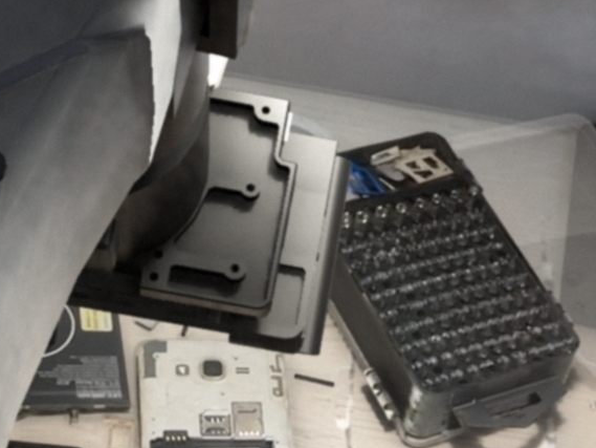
In the actual world, point (158, 282) is how far from the screwdriver bit case near (515, 256)? A rough figure will do.

About 17 inches.

In the actual world, point (388, 174) is how far from point (476, 316)? A rough figure will do.

About 4 inches.

In the actual world, point (533, 313) is how far from point (180, 379)? A rough figure will do.

About 7 inches.

Find the distance between the screwdriver bit case near (515, 256) and the camera. A rough figure will do.

About 32 inches from the camera.

i need the depth for point (533, 313)
A rough figure will do.

Depth: 32 inches.

